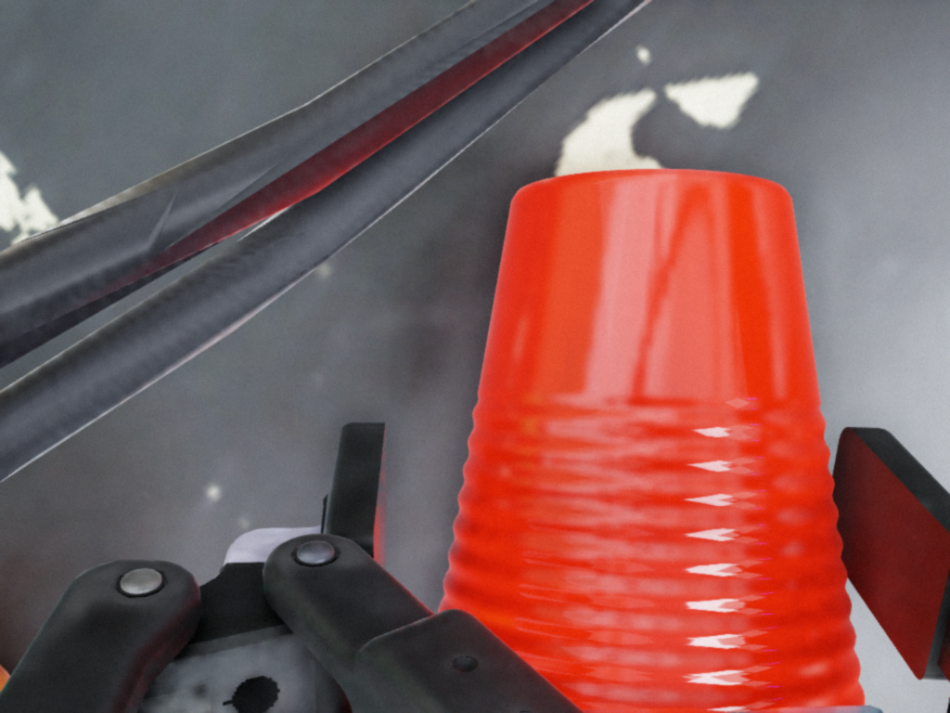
Query: In which lateral direction, left or right, does the surface at 26,109 sit relative to the gripper?
Result: Left.
Query: Along the approach axis, how far is the surface at 61,114 ahead of the jaws? I need it in mm.
Result: 26 mm.
Query: In the wrist camera, up or down from the end effector centerline, how far is the surface at 61,114? I need it in mm.
Result: Up 55 mm.
Query: In this picture, the surface at 61,114 is left of the gripper or right?
Result: Left.
Query: how far is the surface at 741,92 away from the gripper tips
I need it in mm.
Result: 69 mm.
Query: Vertically, in the tool's frame, how far is it from the tool tip's line to the surface at 26,109? I need it in mm.
Result: Up 56 mm.
